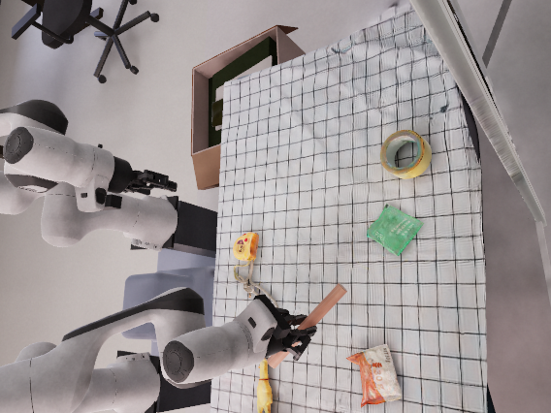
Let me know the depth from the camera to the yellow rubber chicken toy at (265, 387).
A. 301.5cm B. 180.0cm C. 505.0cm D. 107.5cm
D
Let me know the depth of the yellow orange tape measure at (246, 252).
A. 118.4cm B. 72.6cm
A
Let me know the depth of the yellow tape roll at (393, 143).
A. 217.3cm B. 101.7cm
B
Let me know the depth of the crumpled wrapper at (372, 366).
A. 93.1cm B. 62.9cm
A
